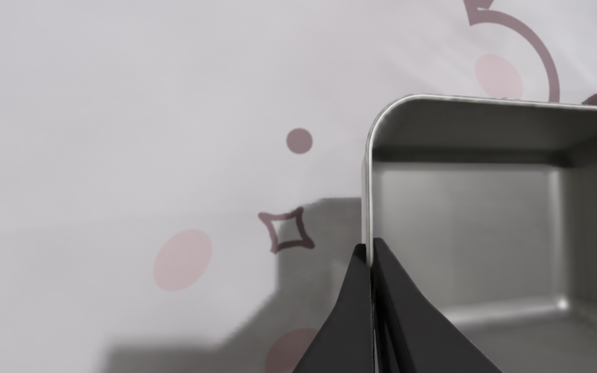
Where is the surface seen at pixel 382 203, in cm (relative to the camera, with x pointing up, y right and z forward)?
(-0.7, 3.8, 12.8)

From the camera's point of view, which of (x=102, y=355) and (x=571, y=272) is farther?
(x=102, y=355)

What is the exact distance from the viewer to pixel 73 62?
0.599ft

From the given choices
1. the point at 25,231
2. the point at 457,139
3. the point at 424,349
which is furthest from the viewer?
the point at 25,231

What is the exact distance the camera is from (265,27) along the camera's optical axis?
7.40 inches

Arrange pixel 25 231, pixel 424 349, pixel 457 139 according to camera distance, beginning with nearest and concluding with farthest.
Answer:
pixel 424 349, pixel 457 139, pixel 25 231

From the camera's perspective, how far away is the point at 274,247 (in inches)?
7.45

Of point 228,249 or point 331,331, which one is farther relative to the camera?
point 228,249

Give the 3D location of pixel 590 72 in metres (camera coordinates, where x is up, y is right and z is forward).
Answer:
(0.091, 0.234, 0.202)

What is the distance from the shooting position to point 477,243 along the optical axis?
0.132 m

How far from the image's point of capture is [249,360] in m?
0.189

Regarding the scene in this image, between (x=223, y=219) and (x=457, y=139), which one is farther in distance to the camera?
(x=223, y=219)

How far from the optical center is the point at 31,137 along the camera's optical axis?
18.2 centimetres

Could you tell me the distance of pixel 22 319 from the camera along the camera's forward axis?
0.183 m

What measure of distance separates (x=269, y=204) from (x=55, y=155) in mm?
112

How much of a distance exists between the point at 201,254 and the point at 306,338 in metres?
0.079

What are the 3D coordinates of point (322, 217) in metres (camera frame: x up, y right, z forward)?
(-0.019, 0.017, 0.191)

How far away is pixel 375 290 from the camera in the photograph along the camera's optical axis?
0.088 m

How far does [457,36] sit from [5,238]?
0.289 m

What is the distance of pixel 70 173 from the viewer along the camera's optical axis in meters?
0.183

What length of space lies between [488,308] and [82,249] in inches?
8.10

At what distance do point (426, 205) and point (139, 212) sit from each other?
6.00 inches

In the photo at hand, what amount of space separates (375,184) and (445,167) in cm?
3.5
